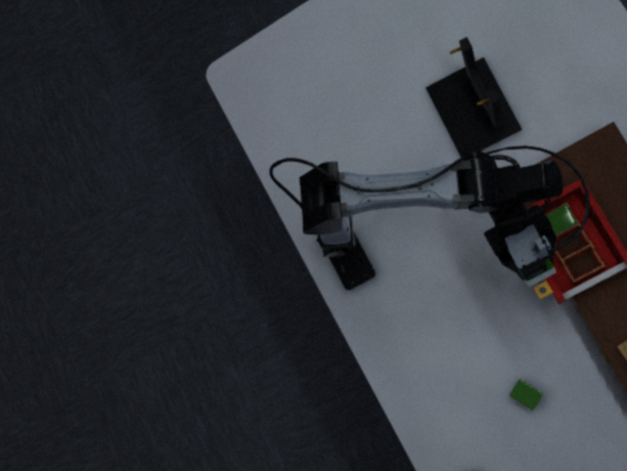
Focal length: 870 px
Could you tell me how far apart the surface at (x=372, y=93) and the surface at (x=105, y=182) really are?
About 1.25 meters, straight-line.
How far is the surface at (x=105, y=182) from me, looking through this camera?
Maybe 2.79 meters.
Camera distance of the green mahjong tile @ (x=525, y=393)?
Around 1.63 meters.
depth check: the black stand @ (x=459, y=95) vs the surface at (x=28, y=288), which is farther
The surface at (x=28, y=288) is more distant.
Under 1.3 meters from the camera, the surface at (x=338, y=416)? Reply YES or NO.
NO
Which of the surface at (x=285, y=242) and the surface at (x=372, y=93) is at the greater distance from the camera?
The farther one is the surface at (x=285, y=242).
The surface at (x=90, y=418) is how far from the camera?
Approximately 2.68 meters.
